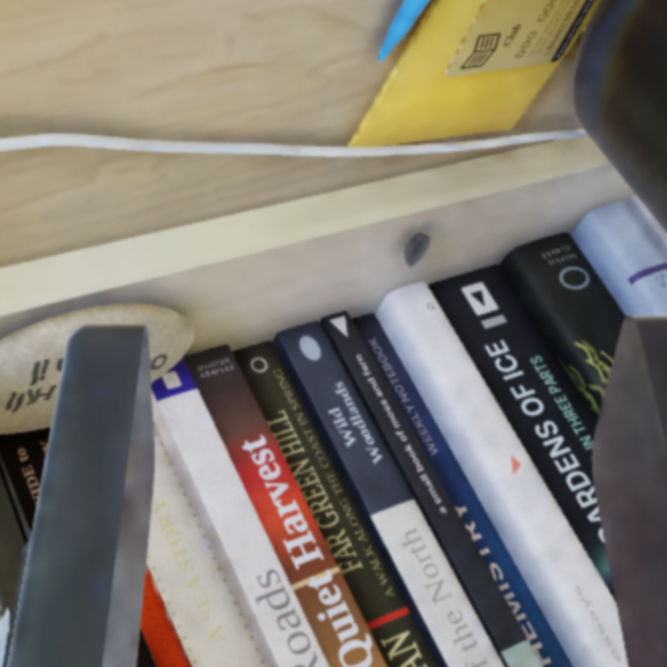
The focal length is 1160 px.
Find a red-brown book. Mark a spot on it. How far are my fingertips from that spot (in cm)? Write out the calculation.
Where the fingertips would meet: at (360, 371), depth ≈ 10.5 cm
Red-brown book: at (220, 387), depth ≈ 45.4 cm
Ahead = object depth − fingertip depth = 45.4 − 10.5 = 34.9 cm
Right of the fingertips ≈ -4.4 cm
Down from the fingertips ≈ 3.6 cm
Straight-line distance = √(ahead² + right² + down²) = √(34.9² + (-4.4)² + 3.6²) = 35.4 cm
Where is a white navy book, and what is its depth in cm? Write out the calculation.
Location: (474, 659)
Edges: (392, 579), (442, 552)
Size in the image = √((442 − 392)² + (579 − 552)²) = 57 px
Actual size ≈ 2.2 cm
Depth = focal length × actual size / size in the image = 1160 × 2.2 / 57 = 44.8 cm
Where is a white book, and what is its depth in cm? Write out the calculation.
Location: (488, 453)
Edges: (495, 528), (552, 496)
Size in the image = √((552 − 495)² + (528 − 496)²) = 65 px
Actual size ≈ 2.6 cm
Depth = focal length × actual size / size in the image = 1160 × 2.6 / 65 = 46.4 cm
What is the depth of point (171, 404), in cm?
44.4
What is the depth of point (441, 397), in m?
0.478
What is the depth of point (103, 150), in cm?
36.1
